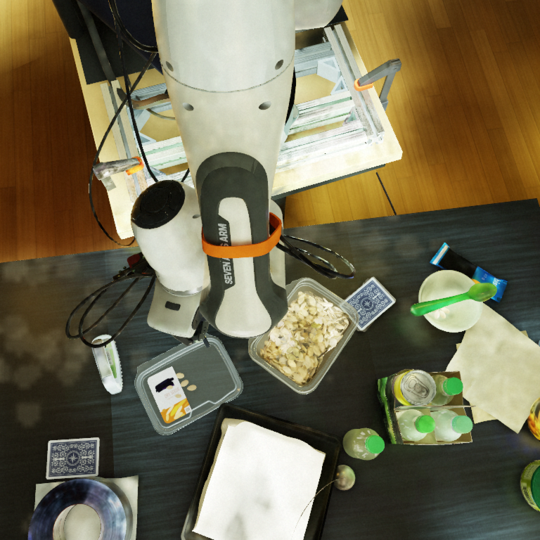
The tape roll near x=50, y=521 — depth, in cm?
82 centimeters
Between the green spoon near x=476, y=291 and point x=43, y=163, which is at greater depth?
point x=43, y=163
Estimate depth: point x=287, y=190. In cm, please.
104 centimeters
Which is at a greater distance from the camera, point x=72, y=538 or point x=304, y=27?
point x=72, y=538
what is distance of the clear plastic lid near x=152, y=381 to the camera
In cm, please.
94 centimeters
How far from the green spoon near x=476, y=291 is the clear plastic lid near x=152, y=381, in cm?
60 centimeters
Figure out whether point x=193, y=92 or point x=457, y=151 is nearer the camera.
point x=193, y=92
